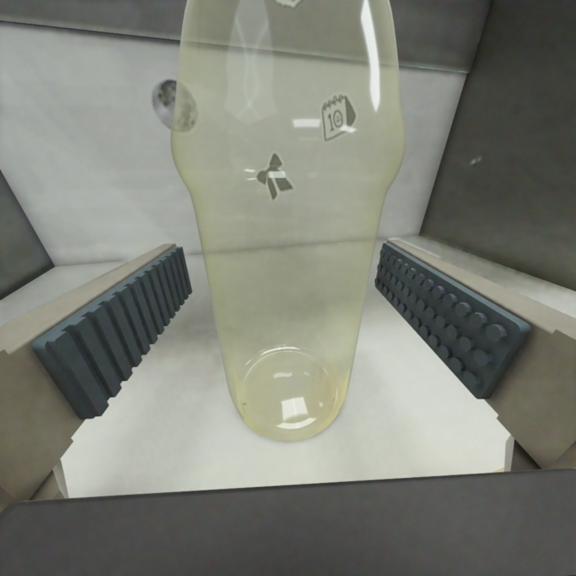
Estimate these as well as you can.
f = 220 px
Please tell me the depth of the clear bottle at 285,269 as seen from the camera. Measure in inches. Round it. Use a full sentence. The distance from the camera to the clear bottle at 285,269 is 2 inches.
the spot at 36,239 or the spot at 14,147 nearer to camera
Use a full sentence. Between the spot at 36,239 and the spot at 14,147, the one closer to the camera is the spot at 14,147.
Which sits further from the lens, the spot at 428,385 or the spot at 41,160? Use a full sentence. Looking at the spot at 41,160 and the spot at 428,385, the one further back is the spot at 41,160.
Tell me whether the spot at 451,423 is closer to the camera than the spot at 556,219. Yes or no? yes
